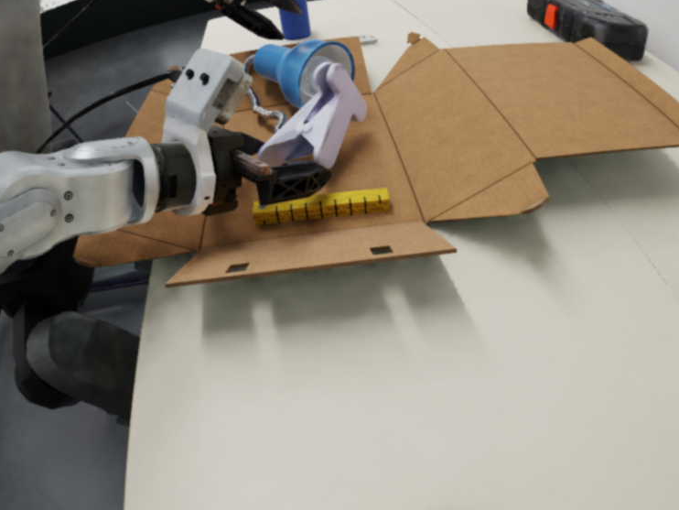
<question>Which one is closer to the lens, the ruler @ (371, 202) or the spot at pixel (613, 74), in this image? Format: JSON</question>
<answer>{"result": "ruler @ (371, 202)"}</answer>
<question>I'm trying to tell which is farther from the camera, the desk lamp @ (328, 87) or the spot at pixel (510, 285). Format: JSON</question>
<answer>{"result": "desk lamp @ (328, 87)"}</answer>
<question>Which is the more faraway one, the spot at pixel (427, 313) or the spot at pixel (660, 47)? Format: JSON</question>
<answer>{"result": "spot at pixel (660, 47)"}</answer>
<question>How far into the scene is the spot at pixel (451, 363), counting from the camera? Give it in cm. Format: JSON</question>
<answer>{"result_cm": 27.3}</answer>
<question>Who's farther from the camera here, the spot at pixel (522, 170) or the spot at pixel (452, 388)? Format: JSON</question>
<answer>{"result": "spot at pixel (522, 170)"}</answer>
